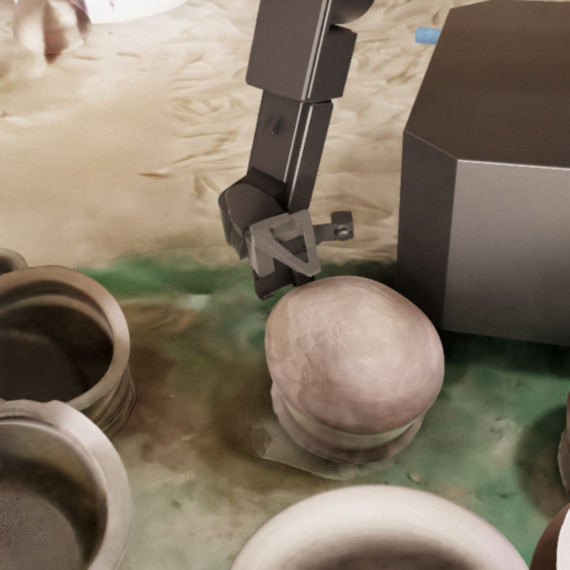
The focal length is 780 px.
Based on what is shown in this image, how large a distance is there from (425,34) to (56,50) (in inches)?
38.54

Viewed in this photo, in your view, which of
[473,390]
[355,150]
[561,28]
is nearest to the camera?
[473,390]

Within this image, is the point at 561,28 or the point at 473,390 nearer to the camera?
the point at 473,390

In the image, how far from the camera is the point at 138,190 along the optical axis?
1.32m

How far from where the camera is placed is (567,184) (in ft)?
2.43

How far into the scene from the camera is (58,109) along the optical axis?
1.68m

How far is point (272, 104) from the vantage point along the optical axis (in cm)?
91.7

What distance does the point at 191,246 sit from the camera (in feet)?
3.75

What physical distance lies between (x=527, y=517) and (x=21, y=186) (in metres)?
1.00

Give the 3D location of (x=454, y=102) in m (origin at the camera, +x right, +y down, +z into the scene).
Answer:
(0.191, -0.205, 0.876)

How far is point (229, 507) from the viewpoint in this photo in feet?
2.47

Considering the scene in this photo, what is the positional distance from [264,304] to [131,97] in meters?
0.89

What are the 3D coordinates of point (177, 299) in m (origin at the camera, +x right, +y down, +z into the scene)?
(-0.140, 0.019, 1.016)

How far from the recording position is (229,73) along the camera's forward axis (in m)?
1.80

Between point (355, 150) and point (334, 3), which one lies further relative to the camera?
point (355, 150)

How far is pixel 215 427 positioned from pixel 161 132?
2.758 feet

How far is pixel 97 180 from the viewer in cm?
135.9

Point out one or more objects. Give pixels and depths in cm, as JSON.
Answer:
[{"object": "clay pot", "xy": [387, 375], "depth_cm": 73.2}]
